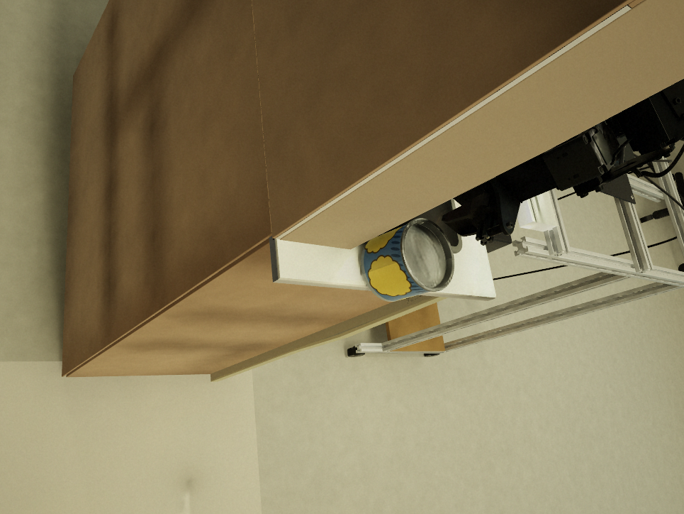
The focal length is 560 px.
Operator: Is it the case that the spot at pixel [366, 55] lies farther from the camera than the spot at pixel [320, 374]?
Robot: no
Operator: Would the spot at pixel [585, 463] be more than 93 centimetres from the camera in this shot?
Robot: yes
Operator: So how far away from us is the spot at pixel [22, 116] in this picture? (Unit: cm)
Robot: 105.0
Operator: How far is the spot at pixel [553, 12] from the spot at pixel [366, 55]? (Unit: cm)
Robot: 14.2
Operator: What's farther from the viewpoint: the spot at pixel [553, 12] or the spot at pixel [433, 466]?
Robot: spot at pixel [433, 466]
